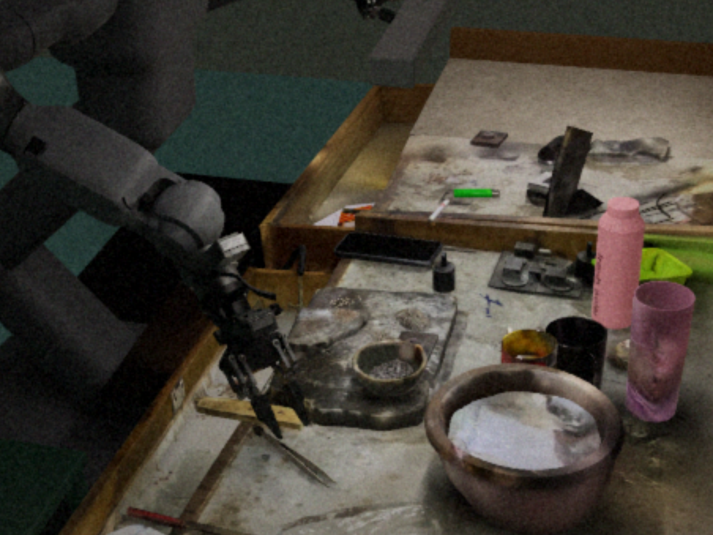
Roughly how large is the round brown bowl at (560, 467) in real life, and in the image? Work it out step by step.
Actual size ≈ 22.6 cm
Edge pixels: (424, 412), (611, 477)
Size in the image = √((611 - 424)² + (477 - 412)²) = 198 px
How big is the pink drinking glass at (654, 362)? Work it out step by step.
Actual size ≈ 18.5 cm
Edge pixels: (646, 421), (666, 281)
Size in the image = √((666 - 646)² + (421 - 281)²) = 141 px
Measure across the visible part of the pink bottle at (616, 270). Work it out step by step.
Actual size ≈ 6.3 cm
Edge pixels: (594, 269), (640, 273)
Size in the image = √((640 - 594)² + (273 - 269)²) = 46 px
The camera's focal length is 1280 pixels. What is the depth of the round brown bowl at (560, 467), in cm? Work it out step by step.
Depth = focal length × actual size / size in the image = 1280 × 22.6 / 198 = 146.1 cm
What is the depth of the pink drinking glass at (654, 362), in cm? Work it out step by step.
Depth = focal length × actual size / size in the image = 1280 × 18.5 / 141 = 167.9 cm
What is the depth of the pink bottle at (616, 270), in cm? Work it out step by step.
Depth = focal length × actual size / size in the image = 1280 × 6.3 / 46 = 175.3 cm
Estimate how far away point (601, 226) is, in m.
1.787
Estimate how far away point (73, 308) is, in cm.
248.5
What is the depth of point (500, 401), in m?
1.573
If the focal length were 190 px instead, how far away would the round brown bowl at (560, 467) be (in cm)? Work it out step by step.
Depth = focal length × actual size / size in the image = 190 × 22.6 / 198 = 21.7 cm
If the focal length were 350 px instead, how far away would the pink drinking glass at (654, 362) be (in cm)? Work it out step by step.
Depth = focal length × actual size / size in the image = 350 × 18.5 / 141 = 45.9 cm
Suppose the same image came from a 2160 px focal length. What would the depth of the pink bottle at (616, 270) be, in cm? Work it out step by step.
Depth = focal length × actual size / size in the image = 2160 × 6.3 / 46 = 295.8 cm
